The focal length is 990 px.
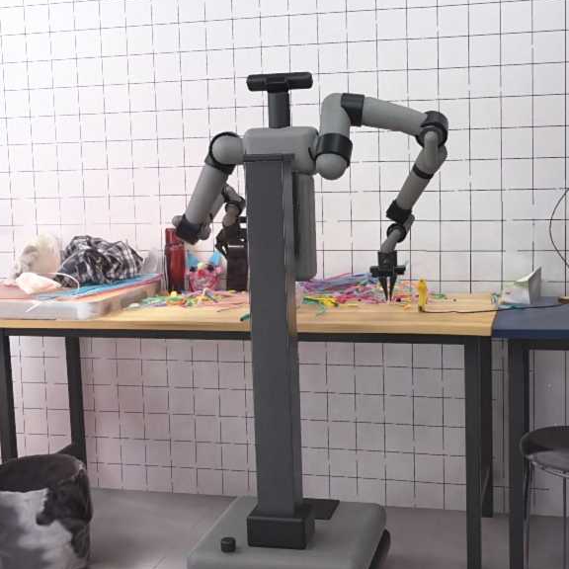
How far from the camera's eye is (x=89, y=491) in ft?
9.838

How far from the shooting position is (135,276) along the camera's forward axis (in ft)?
11.225

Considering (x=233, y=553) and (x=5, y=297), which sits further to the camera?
(x=5, y=297)

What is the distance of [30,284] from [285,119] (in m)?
1.097

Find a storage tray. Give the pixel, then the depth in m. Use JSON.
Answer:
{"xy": [74, 307], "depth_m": 3.031}

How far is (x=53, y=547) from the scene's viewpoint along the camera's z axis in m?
2.882

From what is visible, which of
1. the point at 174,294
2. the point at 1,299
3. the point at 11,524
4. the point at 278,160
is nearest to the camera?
the point at 278,160

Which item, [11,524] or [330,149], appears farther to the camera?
[11,524]

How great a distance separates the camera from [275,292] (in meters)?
2.537

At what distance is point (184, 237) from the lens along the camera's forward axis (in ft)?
9.355

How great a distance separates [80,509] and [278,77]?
4.518ft

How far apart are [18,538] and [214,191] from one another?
1131 millimetres

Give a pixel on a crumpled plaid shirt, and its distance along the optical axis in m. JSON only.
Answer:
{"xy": [94, 262], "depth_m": 3.317}

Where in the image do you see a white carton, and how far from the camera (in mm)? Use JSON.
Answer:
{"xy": [529, 284], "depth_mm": 3077}

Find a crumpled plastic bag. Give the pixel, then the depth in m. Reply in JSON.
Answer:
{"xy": [37, 284], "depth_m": 3.227}

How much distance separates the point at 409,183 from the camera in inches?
108.66

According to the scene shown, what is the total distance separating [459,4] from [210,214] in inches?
42.38

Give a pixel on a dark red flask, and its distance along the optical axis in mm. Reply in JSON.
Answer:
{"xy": [175, 266], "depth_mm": 3496}

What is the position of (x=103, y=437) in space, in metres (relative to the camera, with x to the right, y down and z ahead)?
(-0.680, 0.573, 3.744)

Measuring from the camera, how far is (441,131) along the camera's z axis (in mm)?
2628

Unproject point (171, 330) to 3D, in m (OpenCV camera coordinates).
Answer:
(-0.346, 0.140, 3.046)

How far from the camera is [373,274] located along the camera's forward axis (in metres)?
2.850

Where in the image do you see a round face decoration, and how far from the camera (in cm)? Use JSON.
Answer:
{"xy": [199, 280], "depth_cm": 346.6}
